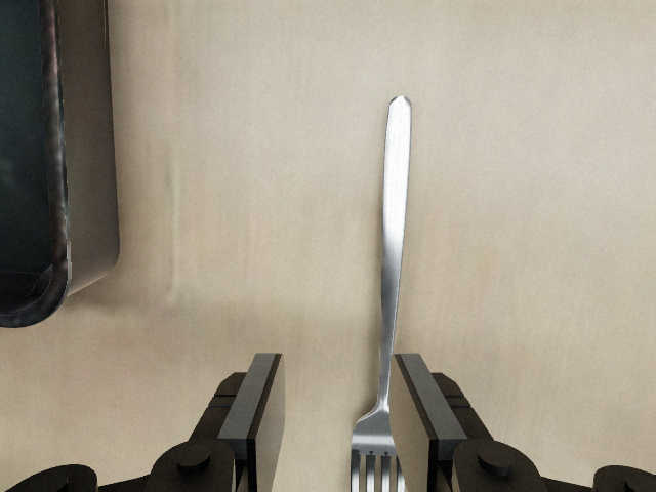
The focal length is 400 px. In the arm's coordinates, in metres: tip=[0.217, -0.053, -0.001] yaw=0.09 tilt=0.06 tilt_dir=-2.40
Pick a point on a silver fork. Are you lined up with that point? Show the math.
Silver fork: at (369, 438)
Going straight down, the gripper lands at: (340, 314)
Offset right in the picture ≈ 0.012 m
Offset up in the picture ≈ -0.053 m
Picture right, in the arm's axes = (cos(yaw), sin(yaw)) = (cos(0.09), sin(0.09)) = (0.996, 0.090)
Picture up, in the arm's axes = (-sin(yaw), cos(yaw)) = (-0.090, 0.996)
Move = offset right × picture right + offset up × picture up = 0.012 × (0.996, 0.090) + (-0.053) × (-0.090, 0.996) = (0.017, -0.052) m
Goal = tip + move = (0.217, -0.053) + (0.017, -0.052) = (0.234, -0.105) m
Distance to move = √(0.017² + (-0.052)²) = 0.055 m
Lined up (within 0.02 m)? 0.055 ≥ 0.02, so no
